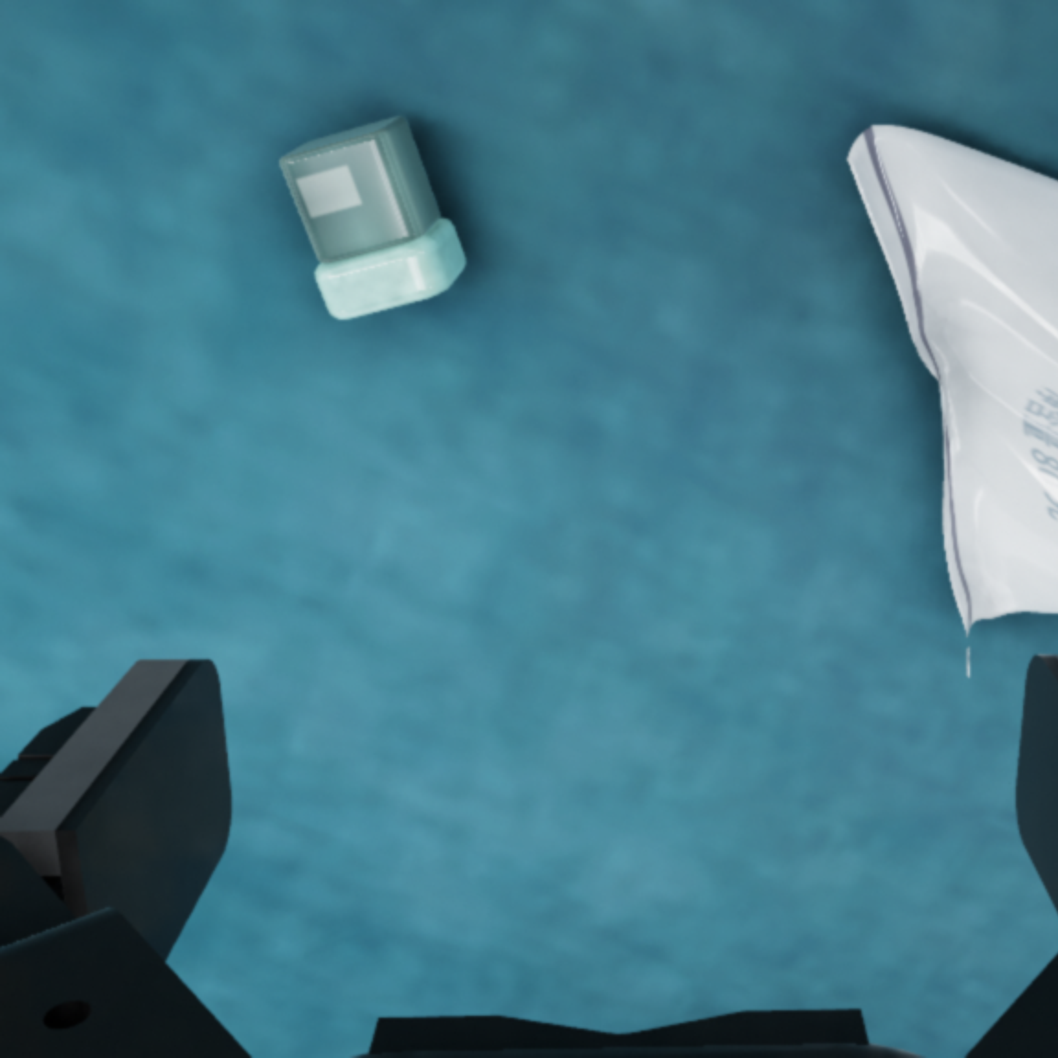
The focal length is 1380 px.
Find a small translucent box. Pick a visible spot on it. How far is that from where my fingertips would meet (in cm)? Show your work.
Where the fingertips would meet: at (629, 714), depth ≈ 15.4 cm
Small translucent box: at (388, 263), depth ≈ 26.1 cm
Forward = object depth − fingertip depth = 26.1 − 15.4 = 10.7 cm
Right of the fingertips ≈ -5.2 cm
Down from the fingertips ≈ -7.1 cm
Straight-line distance = √(forward² + right² + down²) = √(10.7² + (-5.2)² + (-7.1)²) = 13.9 cm
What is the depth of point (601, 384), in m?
0.294
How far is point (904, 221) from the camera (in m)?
0.257
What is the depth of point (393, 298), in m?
0.264
